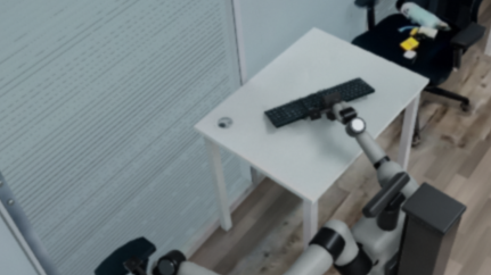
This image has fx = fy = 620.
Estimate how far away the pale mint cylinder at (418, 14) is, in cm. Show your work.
Real span ≈ 26.5 cm
Opposite edges: (402, 5), (443, 29)
Span in the image = sqrt((443 - 402)^2 + (29 - 5)^2) = 48 px
Distance from the camera = focal length * real span / span in the image = 620 * 26.5 / 48 = 342.3 cm
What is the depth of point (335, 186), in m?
3.190
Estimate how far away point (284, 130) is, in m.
2.452
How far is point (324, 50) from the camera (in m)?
2.764
